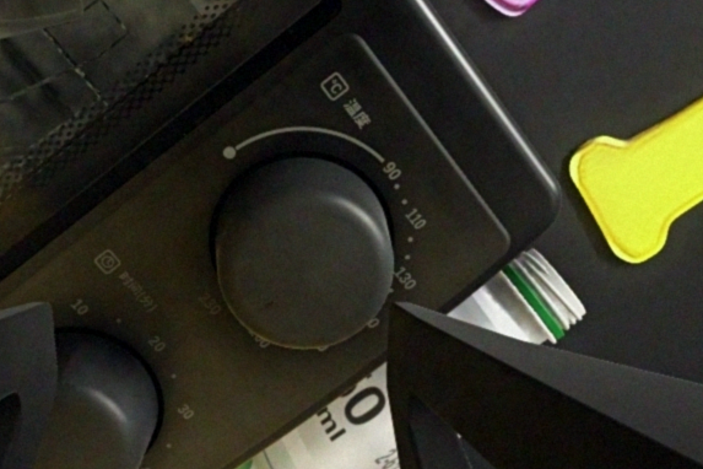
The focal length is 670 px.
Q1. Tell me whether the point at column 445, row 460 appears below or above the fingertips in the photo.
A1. below

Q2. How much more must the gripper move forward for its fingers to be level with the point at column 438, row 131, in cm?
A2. 4.1

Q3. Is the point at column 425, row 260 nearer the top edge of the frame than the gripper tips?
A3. yes

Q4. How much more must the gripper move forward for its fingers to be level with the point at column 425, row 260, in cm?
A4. 4.0

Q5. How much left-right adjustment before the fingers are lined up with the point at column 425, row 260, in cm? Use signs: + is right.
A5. +4.1

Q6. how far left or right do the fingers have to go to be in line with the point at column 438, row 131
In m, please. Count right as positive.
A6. +0.042

